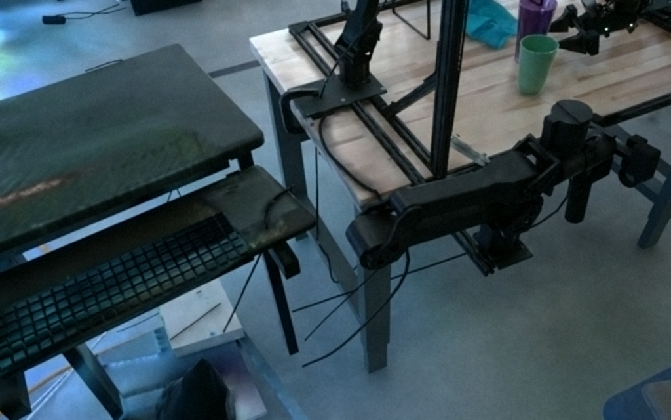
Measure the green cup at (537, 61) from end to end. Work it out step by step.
True span ~ 13.8 cm
Endpoints: (535, 95), (540, 34)
Span in pixels = sqrt((540 - 535)**2 + (95 - 34)**2) = 61 px
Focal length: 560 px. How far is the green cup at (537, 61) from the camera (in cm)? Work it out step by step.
Distance from the camera = focal length * true span / span in pixels = 560 * 13.8 / 61 = 126.7 cm
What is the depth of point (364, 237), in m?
0.836
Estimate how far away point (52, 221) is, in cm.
94.5
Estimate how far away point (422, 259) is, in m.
2.048
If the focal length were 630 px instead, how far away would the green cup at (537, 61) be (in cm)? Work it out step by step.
Distance from the camera = focal length * true span / span in pixels = 630 * 13.8 / 61 = 142.5 cm
